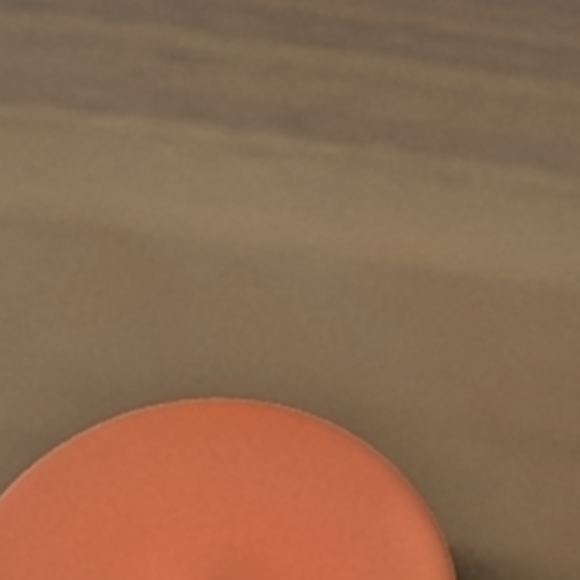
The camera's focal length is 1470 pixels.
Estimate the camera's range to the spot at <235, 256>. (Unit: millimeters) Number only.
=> 123
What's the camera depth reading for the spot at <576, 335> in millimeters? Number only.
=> 116
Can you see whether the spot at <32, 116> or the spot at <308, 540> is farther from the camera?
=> spot at <32, 116>
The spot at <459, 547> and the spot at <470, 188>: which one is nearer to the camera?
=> spot at <459, 547>
